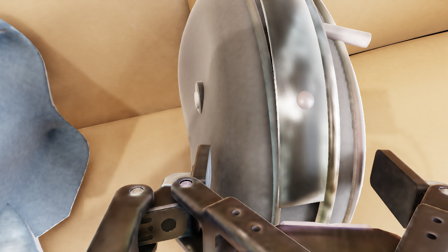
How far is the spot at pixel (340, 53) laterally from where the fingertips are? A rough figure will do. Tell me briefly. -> Approximately 1 inch right.
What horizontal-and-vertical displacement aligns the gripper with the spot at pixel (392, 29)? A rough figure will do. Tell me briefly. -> Translate 7 inches right and 2 inches up.
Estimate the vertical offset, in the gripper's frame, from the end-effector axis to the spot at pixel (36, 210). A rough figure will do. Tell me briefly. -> It's 4 inches down in the gripper's frame.
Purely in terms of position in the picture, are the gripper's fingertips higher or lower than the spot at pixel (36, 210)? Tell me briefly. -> In the picture, the gripper's fingertips appear higher than the spot at pixel (36, 210).
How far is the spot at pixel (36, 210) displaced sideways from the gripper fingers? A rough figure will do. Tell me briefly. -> About 8 inches left.
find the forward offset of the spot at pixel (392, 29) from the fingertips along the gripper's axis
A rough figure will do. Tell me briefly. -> About 10 inches, forward only.
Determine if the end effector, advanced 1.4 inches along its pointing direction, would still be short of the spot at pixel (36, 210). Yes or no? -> yes
